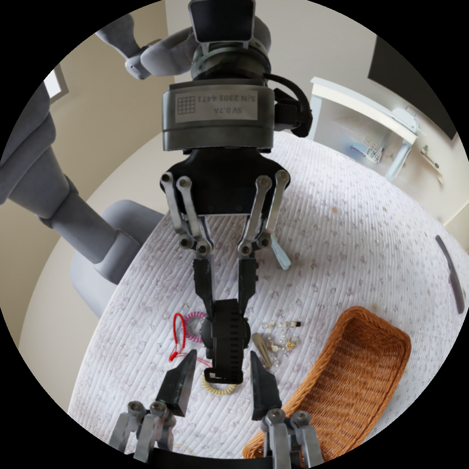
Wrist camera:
1. Along the approach axis only, how far from the fingertips to the purple coil hair tie at pixel x=199, y=313?
I'd say 12.7 cm.
2. the depth at the red cord bracelet at pixel x=173, y=355?
Looks like 20.3 cm.
3. How far should you strafe to line up with the metallic hair clip at pixel x=259, y=343?
Best guess: 4.7 cm to the right.
4. I need the distance from the fingertips to the orange wicker basket at pixel x=357, y=324.
Around 23.9 cm, I'd say.
5. How far is the purple coil hair tie at pixel x=199, y=313 laterally from where the fingertips are?
4.6 cm to the left.
6. how far ahead of the gripper tips is the metallic hair clip at pixel x=259, y=343 along its axis
I'd say 9.8 cm.
